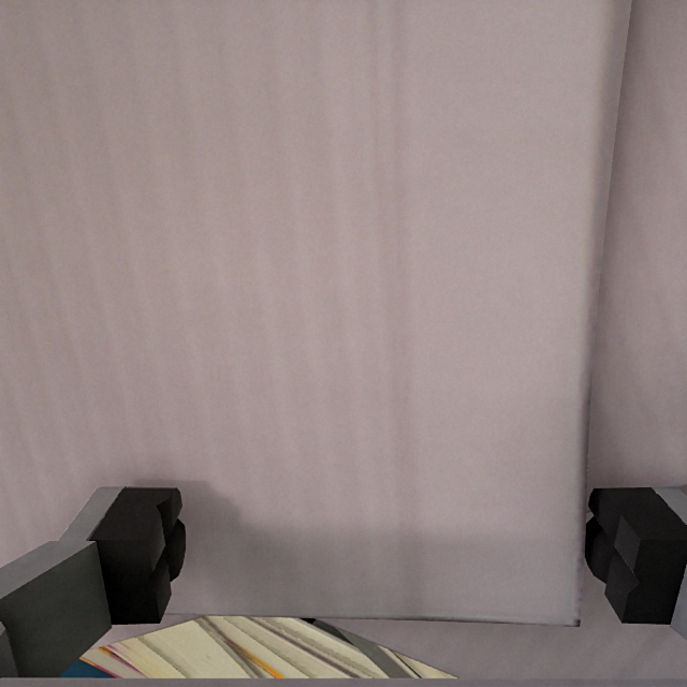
[request] Need depth of the point at (497,129) from the camera.
[reply] Relative to the camera, the point at (497,129) sits at a depth of 8.0 cm.
[request] Is the point at (555,57) less than 3.4 cm from the camera? True or false?
[reply] false
[request] Under 20 cm from the camera, the point at (165,266)? True or false?
[reply] true
[request] What is the true 3D distance from the point at (337,238) to the point at (334,296)?
[reply] The segment joining the point at (337,238) and the point at (334,296) has a length of 1.0 cm.
[request] What's the straight distance from the point at (165,266) over to the point at (569,481)?
[reply] Taking depth into account, the point at (165,266) and the point at (569,481) are 8.2 cm apart.
[request] What's the camera depth reading for the point at (337,238)?
[reply] In camera coordinates, the point at (337,238) has a depth of 8.9 cm.
